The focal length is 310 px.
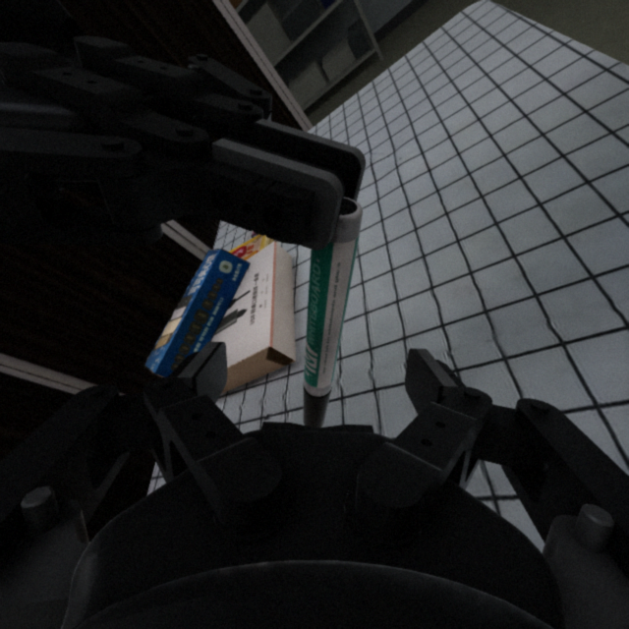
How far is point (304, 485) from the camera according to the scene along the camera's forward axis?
2.66 inches

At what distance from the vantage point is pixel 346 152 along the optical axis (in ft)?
0.310

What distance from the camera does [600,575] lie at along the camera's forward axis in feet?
0.191

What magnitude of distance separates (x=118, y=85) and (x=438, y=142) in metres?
0.465

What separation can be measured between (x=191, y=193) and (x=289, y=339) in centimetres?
32.6

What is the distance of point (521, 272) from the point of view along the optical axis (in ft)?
0.925

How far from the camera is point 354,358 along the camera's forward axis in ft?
1.132

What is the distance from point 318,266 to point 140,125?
6.4 centimetres

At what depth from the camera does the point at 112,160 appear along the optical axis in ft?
0.232

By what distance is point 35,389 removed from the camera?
72.2 centimetres

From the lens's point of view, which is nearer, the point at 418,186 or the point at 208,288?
the point at 418,186

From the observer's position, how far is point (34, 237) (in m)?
0.081

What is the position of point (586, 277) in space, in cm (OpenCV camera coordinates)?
(21.5, -2.9, 24.9)

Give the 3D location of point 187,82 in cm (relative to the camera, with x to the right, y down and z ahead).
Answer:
(-4.2, -7.6, 10.3)

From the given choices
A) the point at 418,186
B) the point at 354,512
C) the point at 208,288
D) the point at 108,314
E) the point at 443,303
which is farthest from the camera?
the point at 108,314

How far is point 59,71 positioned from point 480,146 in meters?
0.435

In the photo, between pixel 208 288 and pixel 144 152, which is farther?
pixel 208 288

